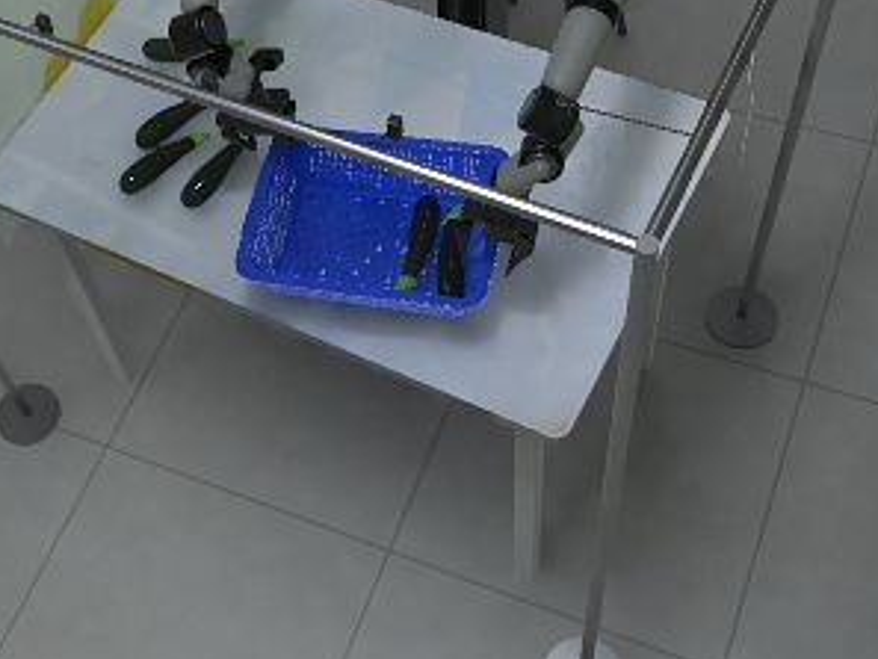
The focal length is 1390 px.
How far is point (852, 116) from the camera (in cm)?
296.4
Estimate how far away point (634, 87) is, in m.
2.192
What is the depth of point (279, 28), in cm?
237.7
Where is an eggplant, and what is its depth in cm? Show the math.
Position in the image: (175, 152)
Edges: (121, 190), (194, 133)
Size in pixels = sqrt((194 - 121)^2 + (190 - 133)^2) = 93 px
True size ≈ 15.5 cm
Distance = focal length * true size / size in pixels = 1390 * 15.5 / 93 = 231.7 cm
